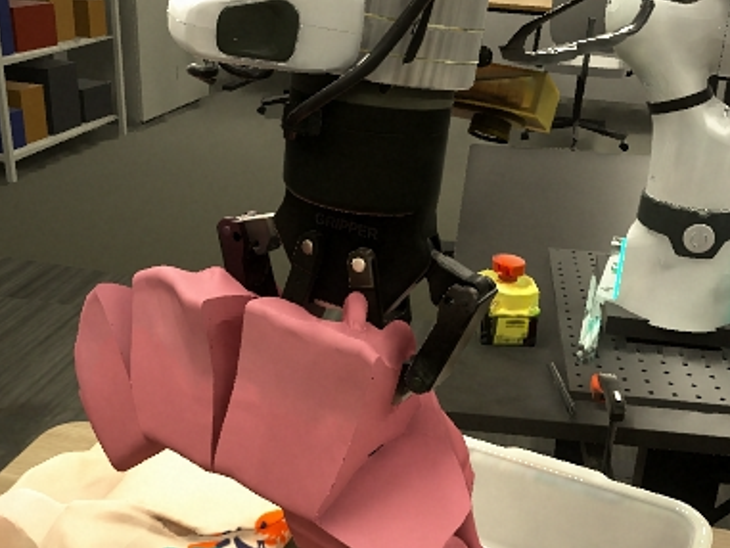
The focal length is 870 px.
> How do point (138, 531) and the pink cloth at pixel (196, 357) compare, which is closer to the camera?
The pink cloth at pixel (196, 357) is in front.
> distance from camera to point (527, 165) (cm)? Round it.
184cm, roughly.
> For this image, determine the depth of point (169, 535). Answer in cm. Round it.
68cm from the camera.
> Depth of point (246, 12) from the viewer (cm)? Round it.
33cm.
> the depth at point (366, 257) (cm)? Round it.
That's 38cm.
> I'd like to know the distance between the pink cloth at pixel (196, 357) and point (138, 531). Answer in cm. Round it.
Around 32cm, point to point.
> Would you say point (702, 322) or point (397, 284) is farther from the camera?
Point (702, 322) is the farther one.
> Measure how far point (397, 284) and point (527, 165) are from each other. Answer in cm. Round it.
~151cm
